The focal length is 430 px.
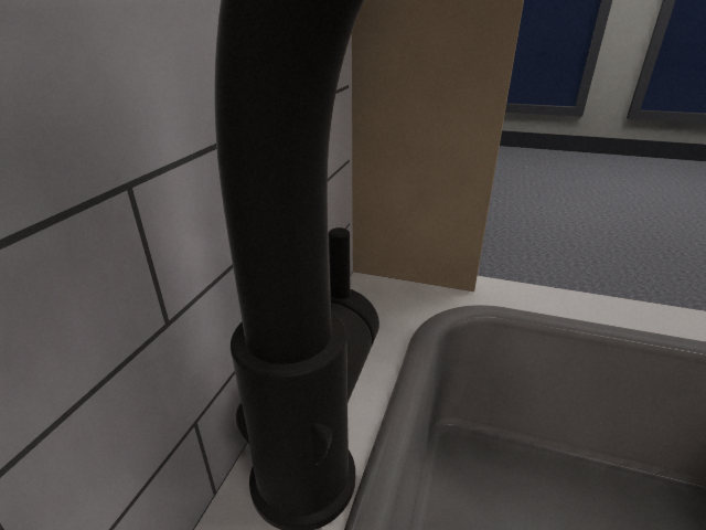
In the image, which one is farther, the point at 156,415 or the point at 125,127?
the point at 156,415

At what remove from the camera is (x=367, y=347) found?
0.502ft

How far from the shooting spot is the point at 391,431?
0.163 m

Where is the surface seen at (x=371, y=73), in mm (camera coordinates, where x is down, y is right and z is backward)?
(-95, 9, -212)

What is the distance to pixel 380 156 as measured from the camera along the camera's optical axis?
231 mm

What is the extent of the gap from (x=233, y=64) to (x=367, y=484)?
0.132 metres

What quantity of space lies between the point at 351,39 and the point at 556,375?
0.199 m

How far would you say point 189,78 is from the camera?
0.104 metres

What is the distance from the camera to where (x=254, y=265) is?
0.095 metres

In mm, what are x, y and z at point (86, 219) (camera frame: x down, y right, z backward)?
(-9, -51, -83)

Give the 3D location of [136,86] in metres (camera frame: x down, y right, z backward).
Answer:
(-0.037, -0.045, -0.089)

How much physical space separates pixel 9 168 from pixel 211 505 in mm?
123

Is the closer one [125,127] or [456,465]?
[125,127]

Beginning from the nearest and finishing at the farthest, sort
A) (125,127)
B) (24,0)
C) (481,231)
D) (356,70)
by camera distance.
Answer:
1. (24,0)
2. (125,127)
3. (356,70)
4. (481,231)

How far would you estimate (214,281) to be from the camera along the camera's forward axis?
12.7 centimetres

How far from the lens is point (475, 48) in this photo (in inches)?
7.59

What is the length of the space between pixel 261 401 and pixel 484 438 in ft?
0.570

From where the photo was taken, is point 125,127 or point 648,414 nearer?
point 125,127

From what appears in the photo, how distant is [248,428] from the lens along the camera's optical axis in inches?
4.87

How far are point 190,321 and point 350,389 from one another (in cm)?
5.3

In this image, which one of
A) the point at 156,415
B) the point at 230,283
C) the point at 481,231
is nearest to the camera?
the point at 156,415

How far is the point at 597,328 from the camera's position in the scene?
0.707ft

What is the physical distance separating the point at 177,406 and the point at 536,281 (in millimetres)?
1489
